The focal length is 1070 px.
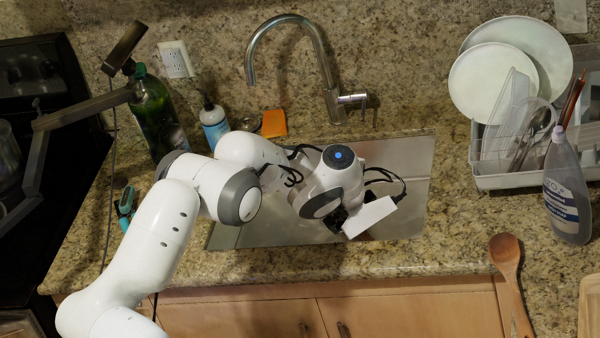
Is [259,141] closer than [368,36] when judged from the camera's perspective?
Yes

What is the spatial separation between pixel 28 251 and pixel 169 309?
385 millimetres

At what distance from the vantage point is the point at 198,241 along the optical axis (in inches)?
98.63

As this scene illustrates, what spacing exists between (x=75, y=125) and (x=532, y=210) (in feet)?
4.153

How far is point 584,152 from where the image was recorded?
2.273 metres

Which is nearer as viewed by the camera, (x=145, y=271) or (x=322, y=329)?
(x=145, y=271)

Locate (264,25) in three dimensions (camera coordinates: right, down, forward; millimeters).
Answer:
(-84, -338, 2510)

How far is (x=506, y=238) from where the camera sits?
2.224 meters

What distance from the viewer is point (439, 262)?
7.391ft

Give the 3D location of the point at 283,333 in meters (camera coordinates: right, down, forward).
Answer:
(-0.038, 0.386, 2.516)

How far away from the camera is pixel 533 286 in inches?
84.07

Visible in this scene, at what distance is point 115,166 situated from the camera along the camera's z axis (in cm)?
283.8

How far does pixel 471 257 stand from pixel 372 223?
0.274 m

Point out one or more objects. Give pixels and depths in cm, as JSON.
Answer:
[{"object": "teal can opener", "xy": [126, 210], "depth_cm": 261.0}, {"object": "wooden spoon", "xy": [506, 258], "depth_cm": 219.6}, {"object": "soap bottle", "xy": [564, 165], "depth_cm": 207.4}, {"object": "faucet", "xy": [332, 90], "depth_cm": 267.4}, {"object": "clear plastic container", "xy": [512, 94], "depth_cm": 226.2}]

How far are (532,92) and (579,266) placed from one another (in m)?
0.478

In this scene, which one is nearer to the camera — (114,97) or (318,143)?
(114,97)

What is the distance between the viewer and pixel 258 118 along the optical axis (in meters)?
2.828

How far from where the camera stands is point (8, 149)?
9.254ft
